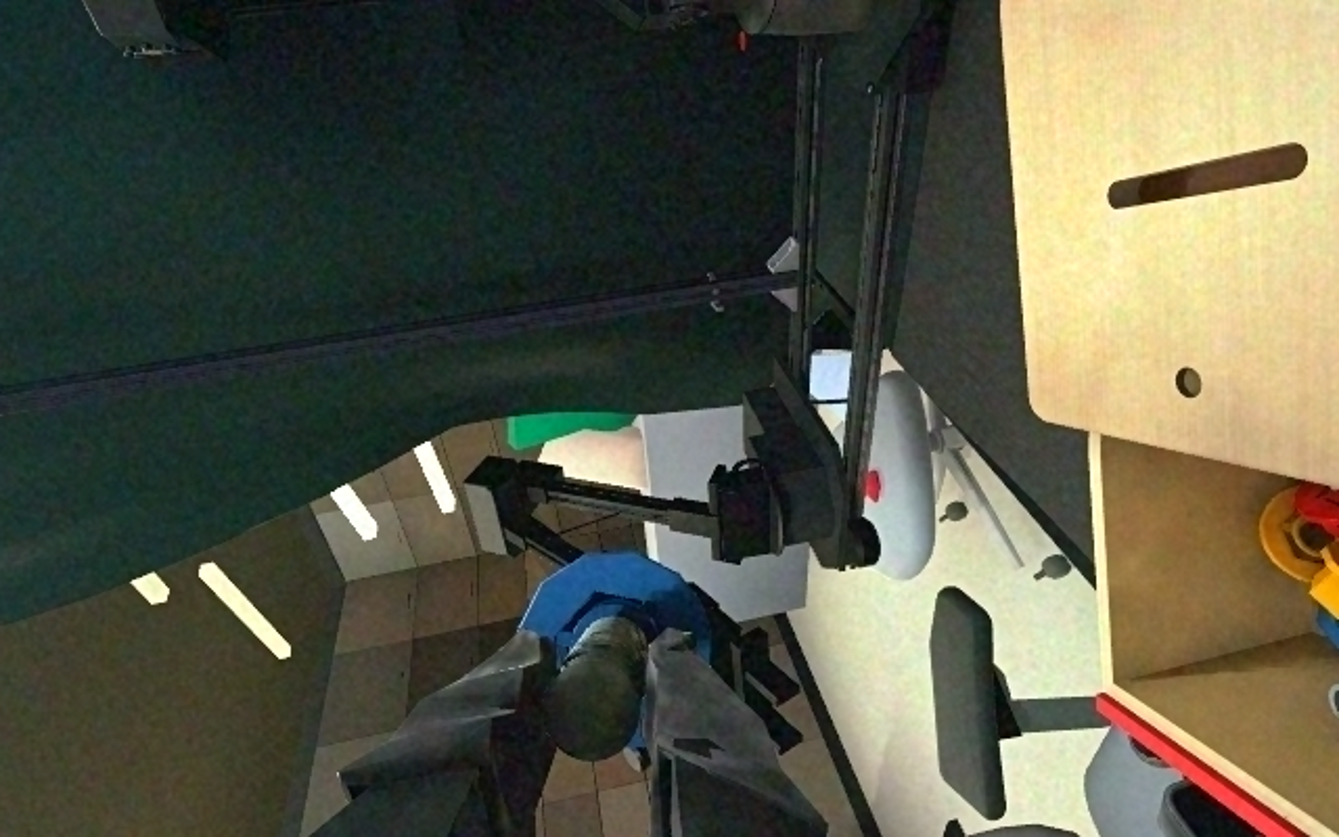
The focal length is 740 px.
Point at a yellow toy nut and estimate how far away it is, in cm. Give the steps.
Pixel: (1289, 549)
Endpoints: (1274, 498), (1304, 581)
Apparent size = sqrt((1304 - 1274)^2 + (581 - 498)^2) = 88 px
Physical size: about 2.8 cm
Depth = focal length * physical size / apparent size = 740 * 2.8 / 88 = 23.5 cm
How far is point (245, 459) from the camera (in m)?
0.822
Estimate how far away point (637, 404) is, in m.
0.953
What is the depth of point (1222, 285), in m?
0.184
